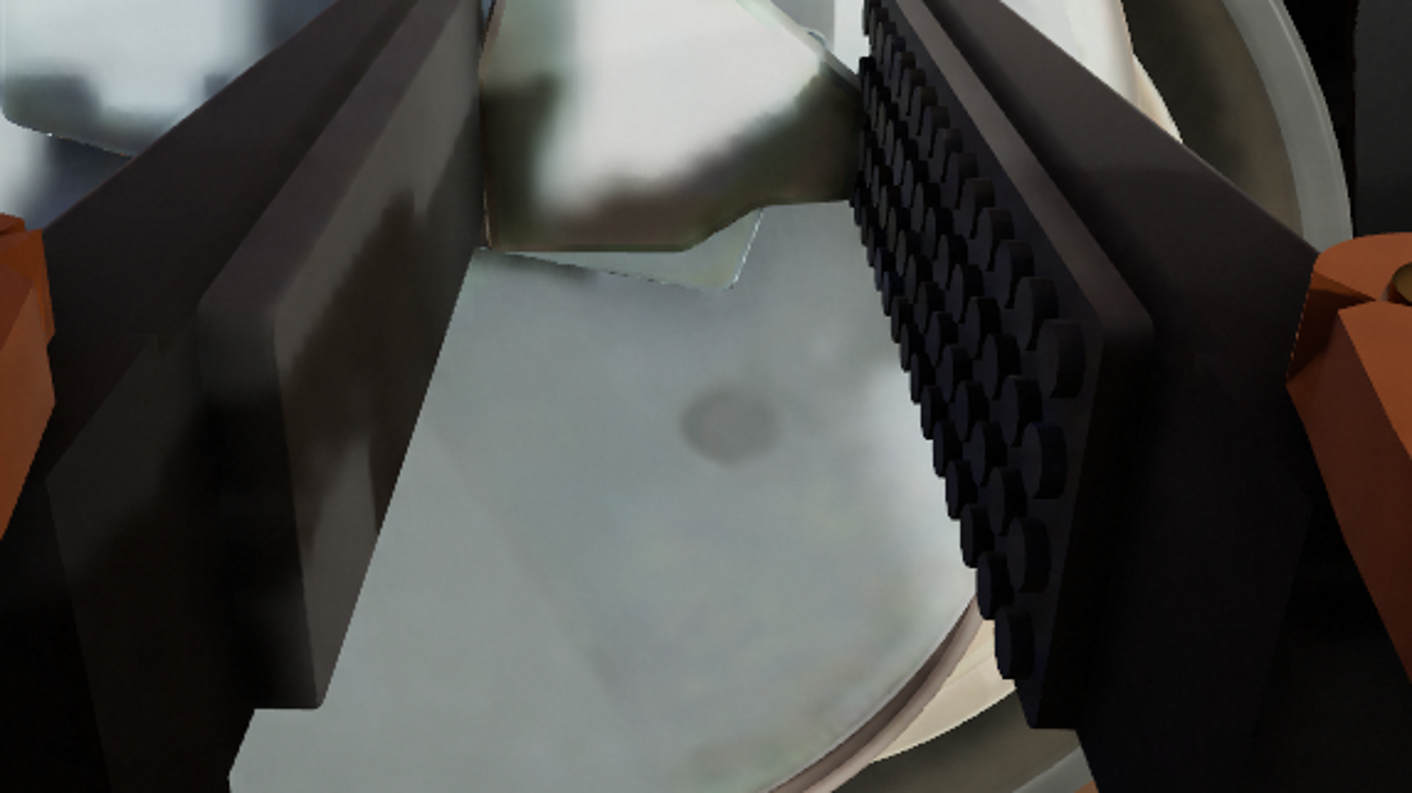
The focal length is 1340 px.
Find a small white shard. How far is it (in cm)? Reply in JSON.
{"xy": [650, 102], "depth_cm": 10.7}
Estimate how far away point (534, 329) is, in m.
0.155
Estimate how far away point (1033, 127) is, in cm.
6.9
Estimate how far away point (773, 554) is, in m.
0.164
